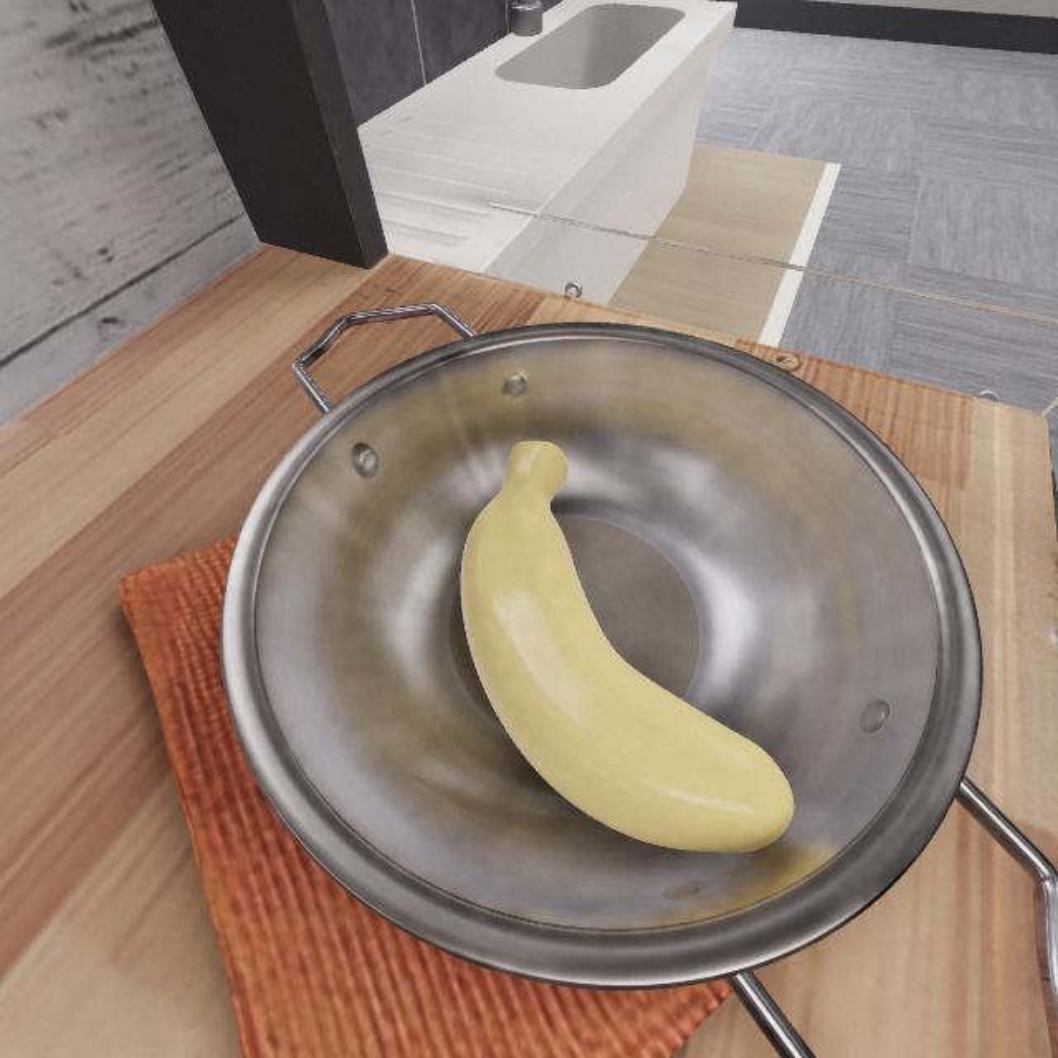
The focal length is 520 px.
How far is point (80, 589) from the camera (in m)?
0.112
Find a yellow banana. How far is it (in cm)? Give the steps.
Pixel: (533, 610)
Opposite edges: (481, 513), (712, 851)
Span in pixels = sqrt((712 - 481)**2 + (851 - 513)**2) = 409 px
Actual span ~ 5.7 cm
Distance from the camera = focal length * actual span / span in pixels = 520 * 5.7 / 409 = 7.2 cm
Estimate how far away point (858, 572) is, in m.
0.080
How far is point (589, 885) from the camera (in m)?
0.063
